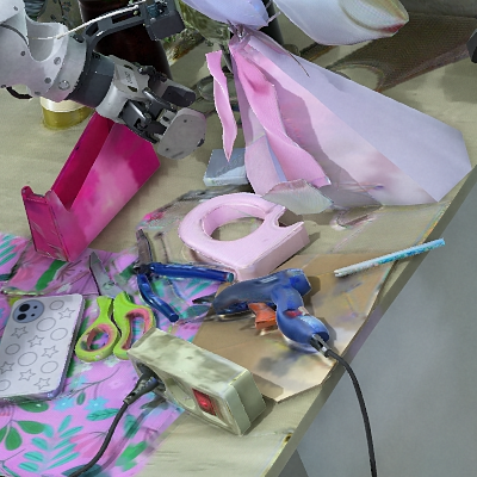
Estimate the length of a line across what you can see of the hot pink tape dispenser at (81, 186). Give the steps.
Real span ≈ 7.7 cm
Endpoints: (61, 169), (114, 216)
Apparent span = √((114 − 61)² + (216 − 169)²) = 71 px
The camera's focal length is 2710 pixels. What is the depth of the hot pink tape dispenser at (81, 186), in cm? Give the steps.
Depth = focal length × real span / apparent span = 2710 × 7.7 / 71 = 293.9 cm
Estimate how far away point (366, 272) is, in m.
2.720
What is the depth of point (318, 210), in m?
2.768
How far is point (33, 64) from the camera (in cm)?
279.2
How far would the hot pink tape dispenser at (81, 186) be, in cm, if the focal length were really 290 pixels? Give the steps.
Depth = focal length × real span / apparent span = 290 × 7.7 / 71 = 31.5 cm
